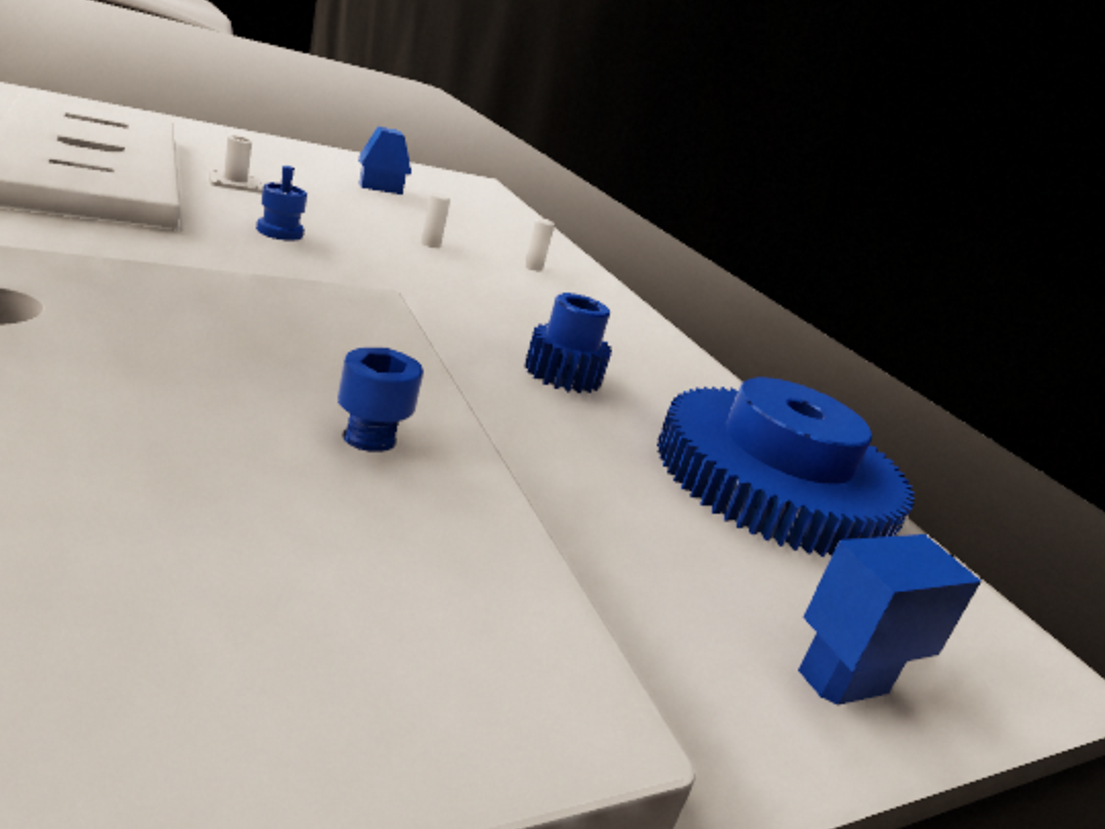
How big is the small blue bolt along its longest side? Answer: 1.8 centimeters end to end.
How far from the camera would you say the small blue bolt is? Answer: Estimated at 12.7 centimeters.
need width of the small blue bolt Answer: Best guess: 1.2 centimeters.
